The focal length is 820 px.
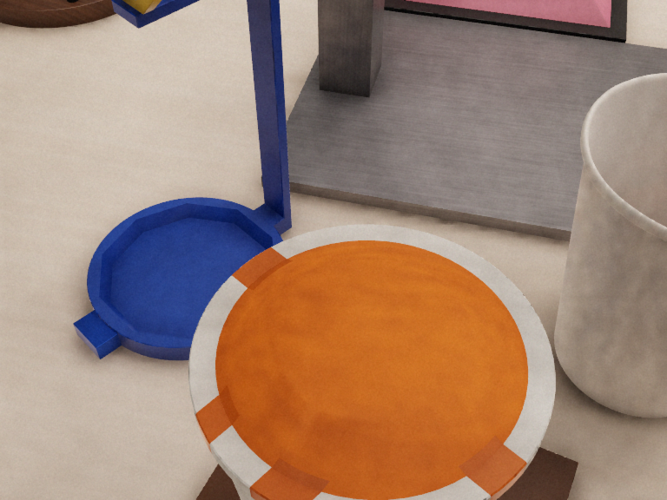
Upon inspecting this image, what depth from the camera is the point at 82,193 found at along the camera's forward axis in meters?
0.34

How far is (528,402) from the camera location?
0.16 m

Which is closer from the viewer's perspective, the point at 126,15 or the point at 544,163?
the point at 126,15

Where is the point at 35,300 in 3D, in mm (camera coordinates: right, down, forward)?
(-111, 19, 303)

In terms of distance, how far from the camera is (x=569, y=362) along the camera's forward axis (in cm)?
27.4

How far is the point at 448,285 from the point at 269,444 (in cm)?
5.1

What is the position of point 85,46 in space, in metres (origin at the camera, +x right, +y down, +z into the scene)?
(-0.126, -0.103, 0.415)

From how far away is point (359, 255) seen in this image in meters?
0.18

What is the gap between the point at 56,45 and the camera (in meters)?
0.41

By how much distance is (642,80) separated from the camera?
0.24 meters

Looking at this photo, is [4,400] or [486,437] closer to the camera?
[486,437]

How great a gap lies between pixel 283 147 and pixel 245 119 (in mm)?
86

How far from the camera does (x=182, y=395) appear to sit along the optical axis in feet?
0.90

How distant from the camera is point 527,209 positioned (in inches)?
12.83

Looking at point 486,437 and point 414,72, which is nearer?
point 486,437

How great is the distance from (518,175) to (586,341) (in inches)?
4.02

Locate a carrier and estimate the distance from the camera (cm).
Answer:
(148, 251), 31.5 cm

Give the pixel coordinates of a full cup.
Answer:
[471, 384]

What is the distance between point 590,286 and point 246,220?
0.14 m
